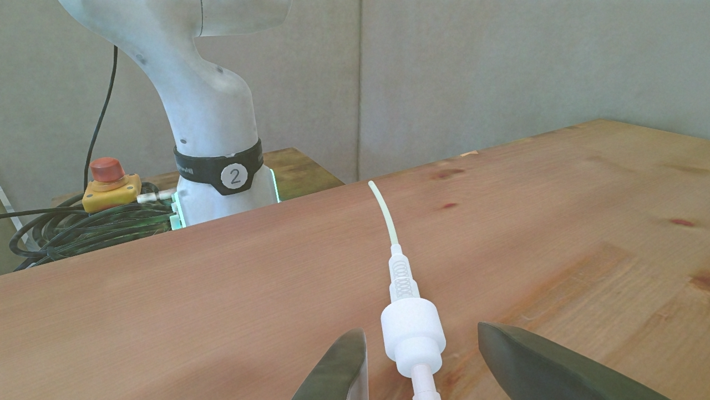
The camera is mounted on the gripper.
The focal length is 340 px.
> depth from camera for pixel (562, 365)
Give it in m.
0.100 m
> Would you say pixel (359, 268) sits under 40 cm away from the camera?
yes
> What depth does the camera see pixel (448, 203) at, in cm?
30.1 cm
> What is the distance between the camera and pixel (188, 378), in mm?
155 mm
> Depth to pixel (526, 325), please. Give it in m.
0.181 m
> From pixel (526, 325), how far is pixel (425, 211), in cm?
12.5 cm
